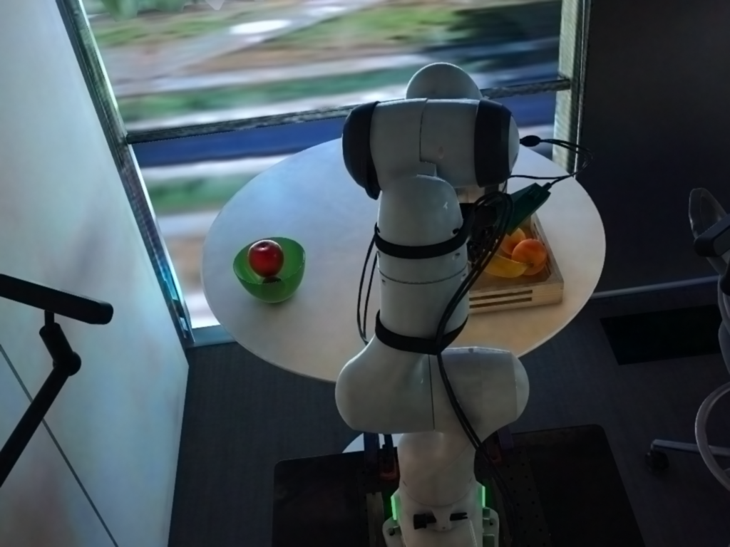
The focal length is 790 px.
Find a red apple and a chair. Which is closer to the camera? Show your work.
Red apple: at (268, 259), depth ~ 164.2 cm
Chair: at (654, 463), depth ~ 244.0 cm
Comparison: 164.2 < 244.0
Closer: red apple
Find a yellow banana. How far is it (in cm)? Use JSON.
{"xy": [507, 265], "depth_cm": 155.4}
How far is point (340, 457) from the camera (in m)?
1.44
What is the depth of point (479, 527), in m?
1.17
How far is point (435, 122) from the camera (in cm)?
92.4
